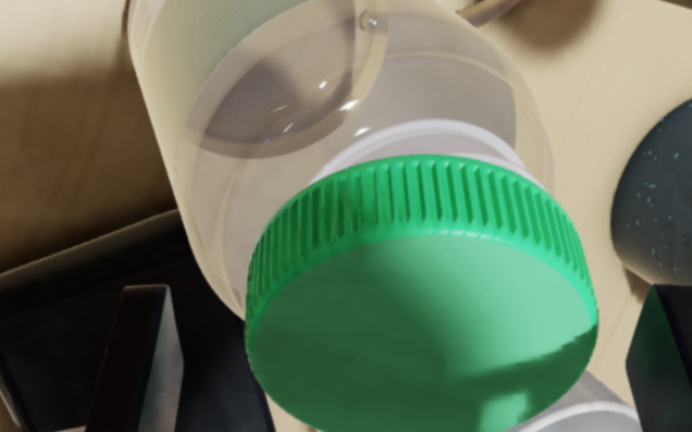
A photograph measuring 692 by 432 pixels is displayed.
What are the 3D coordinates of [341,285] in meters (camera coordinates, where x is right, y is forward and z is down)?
(-0.001, 0.134, 0.011)

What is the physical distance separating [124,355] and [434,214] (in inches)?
1.94

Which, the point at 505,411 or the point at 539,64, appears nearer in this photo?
the point at 505,411

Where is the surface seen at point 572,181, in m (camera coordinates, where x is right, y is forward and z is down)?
(0.100, 0.382, -0.015)

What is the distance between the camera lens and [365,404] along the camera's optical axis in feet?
0.512

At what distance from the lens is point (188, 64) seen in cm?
18.5

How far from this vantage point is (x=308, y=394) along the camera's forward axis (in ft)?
0.504

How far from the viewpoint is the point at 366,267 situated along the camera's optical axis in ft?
0.431

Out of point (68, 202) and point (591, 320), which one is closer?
point (591, 320)

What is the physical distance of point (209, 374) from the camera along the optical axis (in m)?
0.305

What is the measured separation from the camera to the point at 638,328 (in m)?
0.143

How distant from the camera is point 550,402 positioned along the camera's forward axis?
156 millimetres

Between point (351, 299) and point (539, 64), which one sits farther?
point (539, 64)

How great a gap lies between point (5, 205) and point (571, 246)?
0.651 ft

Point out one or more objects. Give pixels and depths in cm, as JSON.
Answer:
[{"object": "green lid", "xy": [442, 333], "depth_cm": 14.3}]

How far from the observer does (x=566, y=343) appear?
0.475 feet
